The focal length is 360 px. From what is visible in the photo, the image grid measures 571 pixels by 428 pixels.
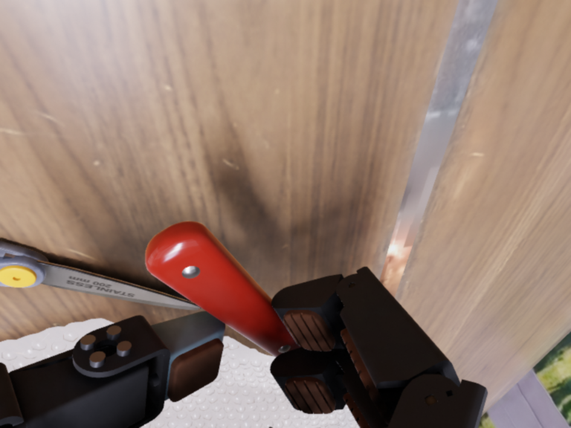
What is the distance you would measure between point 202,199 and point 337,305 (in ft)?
0.289

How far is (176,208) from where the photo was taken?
0.175 m

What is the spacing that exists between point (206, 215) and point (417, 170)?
0.114 metres

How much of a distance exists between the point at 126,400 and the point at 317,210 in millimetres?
127

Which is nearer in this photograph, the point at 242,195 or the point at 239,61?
the point at 239,61

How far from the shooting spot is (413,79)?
158 millimetres

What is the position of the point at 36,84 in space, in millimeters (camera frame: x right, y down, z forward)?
(-86, -45, 126)

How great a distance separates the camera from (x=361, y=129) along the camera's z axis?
17.0cm

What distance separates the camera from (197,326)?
124mm

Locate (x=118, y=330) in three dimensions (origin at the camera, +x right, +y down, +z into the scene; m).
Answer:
(-0.049, 0.034, 0.106)

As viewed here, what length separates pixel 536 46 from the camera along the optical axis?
0.161 metres

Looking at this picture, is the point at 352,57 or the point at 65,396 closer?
the point at 65,396

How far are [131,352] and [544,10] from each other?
0.201 meters

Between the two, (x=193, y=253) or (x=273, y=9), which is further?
(x=273, y=9)

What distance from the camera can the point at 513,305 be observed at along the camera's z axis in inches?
13.45

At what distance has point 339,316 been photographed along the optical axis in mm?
120

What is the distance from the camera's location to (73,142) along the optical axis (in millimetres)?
142
